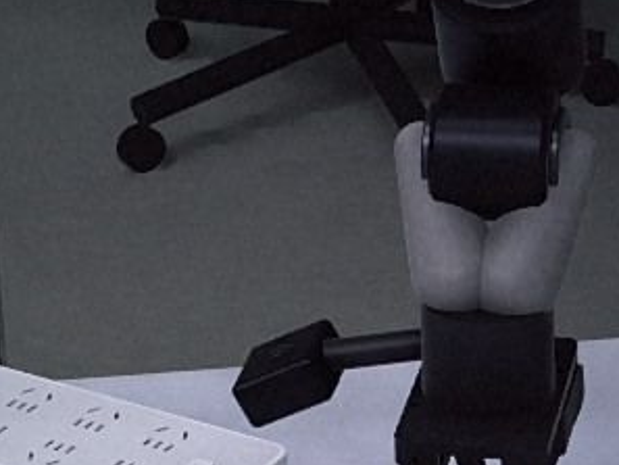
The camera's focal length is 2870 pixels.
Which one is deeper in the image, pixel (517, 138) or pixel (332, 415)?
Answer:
Pixel (332, 415) is more distant.
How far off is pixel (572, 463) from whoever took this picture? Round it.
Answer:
Close to 57 inches.
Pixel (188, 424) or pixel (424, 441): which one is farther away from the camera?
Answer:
Pixel (188, 424), I'd say.
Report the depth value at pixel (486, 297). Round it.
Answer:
47 inches.
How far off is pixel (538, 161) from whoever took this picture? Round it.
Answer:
Roughly 47 inches from the viewpoint.
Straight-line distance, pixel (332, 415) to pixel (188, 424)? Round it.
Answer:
About 4 inches apart.
